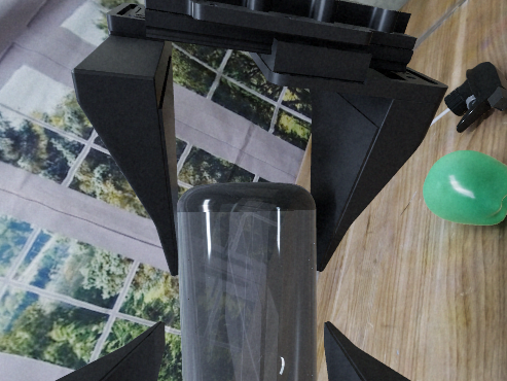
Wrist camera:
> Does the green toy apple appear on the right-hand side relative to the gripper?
yes
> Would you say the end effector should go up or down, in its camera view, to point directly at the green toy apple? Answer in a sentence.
For pointing at the green toy apple, the required shift in the wrist image is up.
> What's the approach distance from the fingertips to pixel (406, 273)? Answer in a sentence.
The forward offset of pixel (406, 273) from the gripper's fingertips along the gripper's axis is 0.229 metres.
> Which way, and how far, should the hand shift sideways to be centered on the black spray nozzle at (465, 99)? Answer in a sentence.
The off-center distance of the black spray nozzle at (465, 99) from the gripper centerline is 0.246 metres to the right.
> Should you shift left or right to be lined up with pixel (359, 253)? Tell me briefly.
In this image, pixel (359, 253) sits on the gripper's right.
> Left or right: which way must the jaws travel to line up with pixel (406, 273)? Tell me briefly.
Relative to my fingers, pixel (406, 273) is on my right.
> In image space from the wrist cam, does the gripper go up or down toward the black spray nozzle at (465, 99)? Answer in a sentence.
In the gripper's camera frame, the direction toward the black spray nozzle at (465, 99) is up.
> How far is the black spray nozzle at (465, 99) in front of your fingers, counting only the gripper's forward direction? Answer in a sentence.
The fingertips would come level with the black spray nozzle at (465, 99) after a forward move of 0.244 metres.
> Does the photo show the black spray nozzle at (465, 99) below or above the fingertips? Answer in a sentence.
The black spray nozzle at (465, 99) appears above the fingertips in the photo.
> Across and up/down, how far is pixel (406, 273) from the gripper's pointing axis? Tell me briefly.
Move 0.176 metres to the right and 0.019 metres down.
